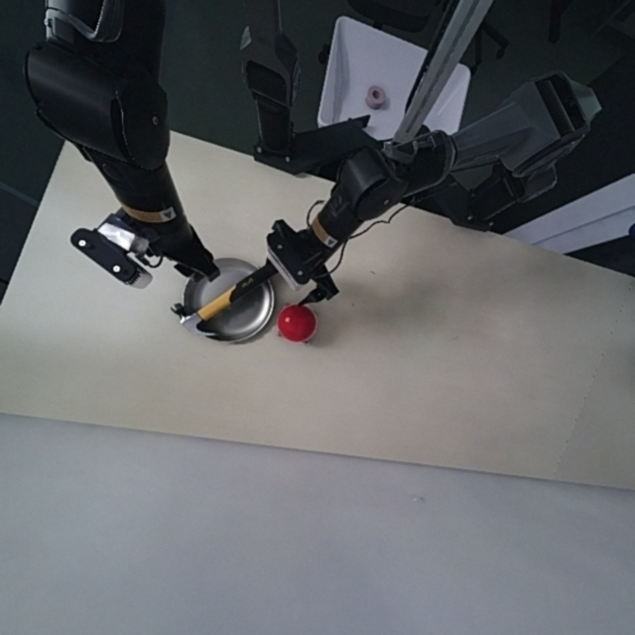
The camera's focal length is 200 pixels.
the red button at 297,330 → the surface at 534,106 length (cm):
45.8
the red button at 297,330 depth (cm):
43.3
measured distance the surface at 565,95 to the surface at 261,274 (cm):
53.6
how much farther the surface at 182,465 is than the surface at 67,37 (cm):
23.2
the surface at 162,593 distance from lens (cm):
18.9
